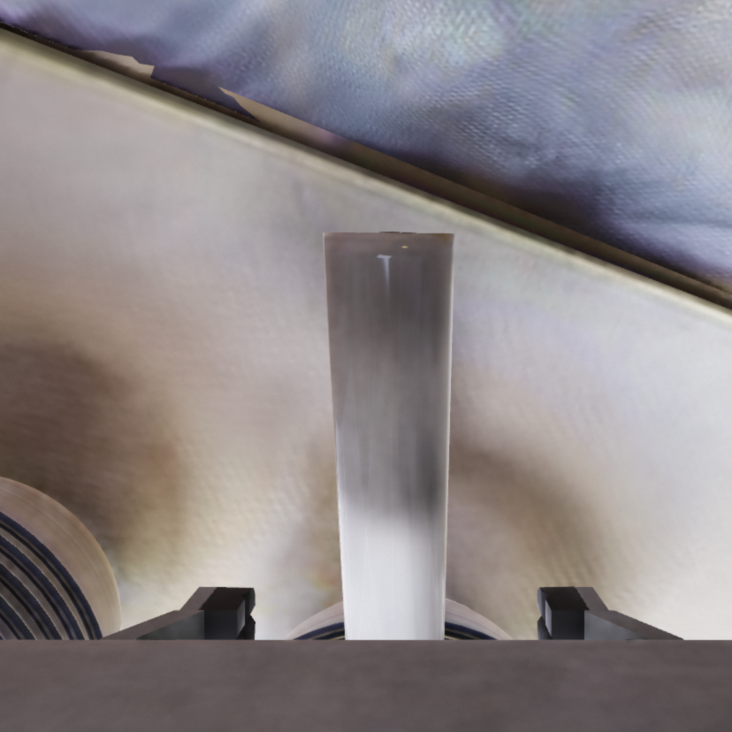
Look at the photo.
**Question:** State the distance between the gripper fingertips and point <583, 1>. I need it in cm. Leave out the unit.
**Answer:** 31.1

**Question:** Side of point <19, 317> with respect to the end effector: left or right?
**Answer:** left

**Question:** how far forward along the tool axis is point <19, 317> relative to the finger tips
I need it in cm. Leave out the unit.
**Answer:** 15.2

**Question:** Where does point <19, 317> lie vertically with respect to the gripper's line of approach, according to the wrist camera? I need it in cm.
**Answer:** 8.4 up

